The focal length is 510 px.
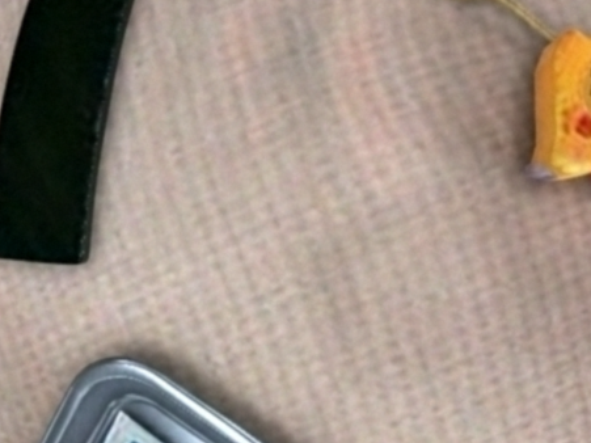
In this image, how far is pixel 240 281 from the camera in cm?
25.1

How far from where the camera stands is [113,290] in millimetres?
258

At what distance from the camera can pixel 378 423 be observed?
24.2cm

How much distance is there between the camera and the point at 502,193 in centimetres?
24.0

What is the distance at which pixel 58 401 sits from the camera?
10.26 inches

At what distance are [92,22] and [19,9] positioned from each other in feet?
0.22

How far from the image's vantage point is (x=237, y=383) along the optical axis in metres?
0.25

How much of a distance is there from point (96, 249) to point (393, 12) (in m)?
0.20

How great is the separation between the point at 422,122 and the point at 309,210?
0.230ft

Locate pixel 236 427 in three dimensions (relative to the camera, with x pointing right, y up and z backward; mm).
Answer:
(-31, -97, -231)

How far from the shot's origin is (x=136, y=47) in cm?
26.2

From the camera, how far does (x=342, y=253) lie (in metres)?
0.25

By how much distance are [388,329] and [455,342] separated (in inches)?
1.36

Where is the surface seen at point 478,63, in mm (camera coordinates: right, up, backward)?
(90, 83, -243)
